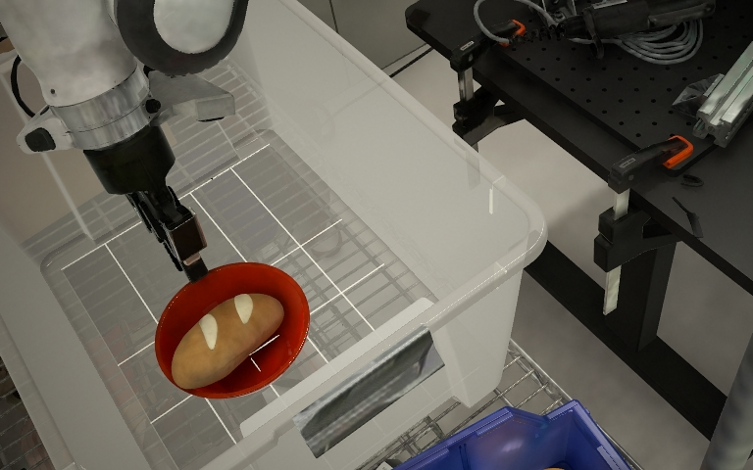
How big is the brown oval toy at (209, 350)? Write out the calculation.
Real span ≈ 13.4 cm
Endpoints: (175, 382), (270, 295)
Span in pixels = sqrt((270 - 175)^2 + (382 - 295)^2) = 129 px
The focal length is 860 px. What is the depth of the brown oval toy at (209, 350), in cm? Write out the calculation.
Distance from the camera = focal length * real span / span in pixels = 860 * 13.4 / 129 = 89.3 cm
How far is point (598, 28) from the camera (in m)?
1.00
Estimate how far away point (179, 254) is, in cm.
83.2
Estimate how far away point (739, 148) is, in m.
0.93
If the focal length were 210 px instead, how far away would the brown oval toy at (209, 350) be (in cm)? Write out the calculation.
Distance from the camera = focal length * real span / span in pixels = 210 * 13.4 / 129 = 21.8 cm
